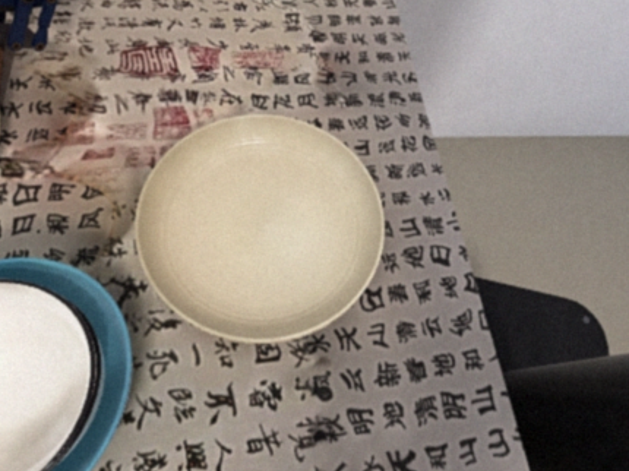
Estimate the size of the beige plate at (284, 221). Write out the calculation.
Physical span ~ 19.5 cm
Edge pixels: (134, 228), (384, 228)
Span in the image = 384 - 134 = 250 px
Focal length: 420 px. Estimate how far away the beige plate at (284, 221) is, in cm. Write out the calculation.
Depth = focal length * physical span / span in the image = 420 * 19.5 / 250 = 32.8 cm
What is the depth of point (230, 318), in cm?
31.3
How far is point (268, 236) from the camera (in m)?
0.353
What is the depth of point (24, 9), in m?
0.331
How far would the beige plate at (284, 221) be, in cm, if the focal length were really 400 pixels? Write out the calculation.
Depth = focal length * physical span / span in the image = 400 * 19.5 / 250 = 31.2 cm
